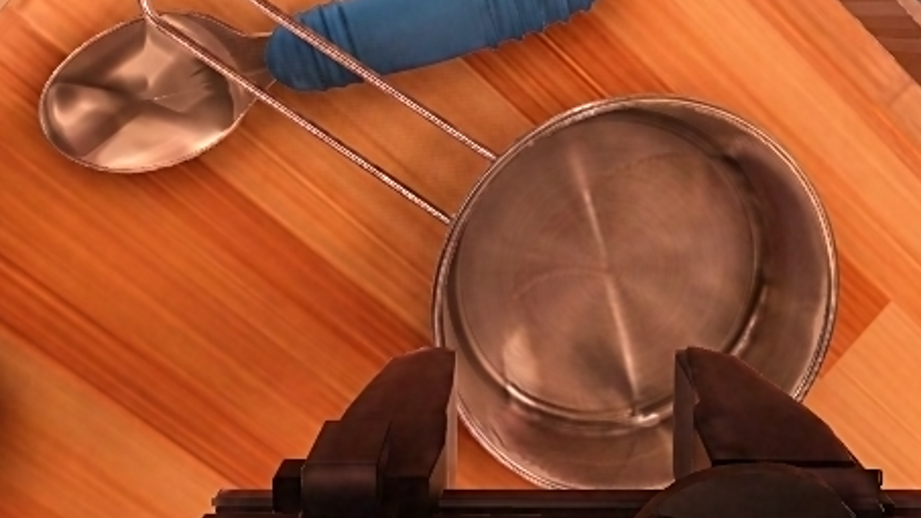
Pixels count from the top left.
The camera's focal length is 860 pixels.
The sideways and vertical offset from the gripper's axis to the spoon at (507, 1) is 1.1 cm left and 7.4 cm up.
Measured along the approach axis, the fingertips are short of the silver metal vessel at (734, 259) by 8.0 cm.
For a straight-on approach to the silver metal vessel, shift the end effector 5.2 cm right and 0.5 cm up.
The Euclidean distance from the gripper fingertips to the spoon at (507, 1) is 9.3 cm.
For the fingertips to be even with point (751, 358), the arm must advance 7.3 cm.
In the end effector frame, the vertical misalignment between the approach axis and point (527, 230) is 1.6 cm up.
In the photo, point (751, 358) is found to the right of the gripper.
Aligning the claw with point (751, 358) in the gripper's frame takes 5.5 cm right and 2.1 cm down.
